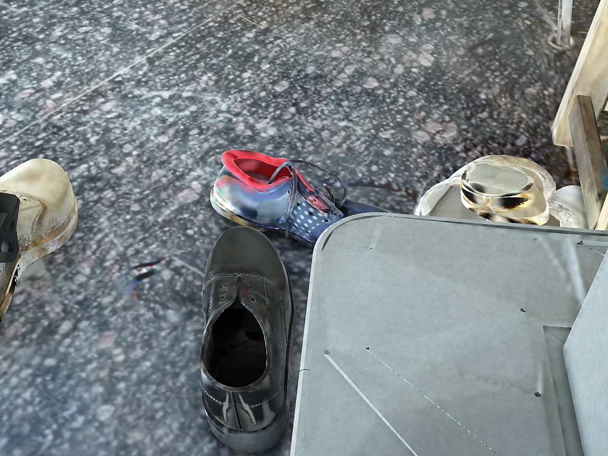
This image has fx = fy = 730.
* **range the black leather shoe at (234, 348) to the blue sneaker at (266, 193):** 193mm
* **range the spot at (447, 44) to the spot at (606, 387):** 913mm
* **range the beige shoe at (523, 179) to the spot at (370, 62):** 381mm
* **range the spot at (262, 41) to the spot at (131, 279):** 547mm
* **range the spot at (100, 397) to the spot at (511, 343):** 419mm
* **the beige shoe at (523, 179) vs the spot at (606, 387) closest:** the spot at (606, 387)
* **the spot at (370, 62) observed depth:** 1167mm
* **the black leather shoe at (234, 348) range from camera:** 736mm
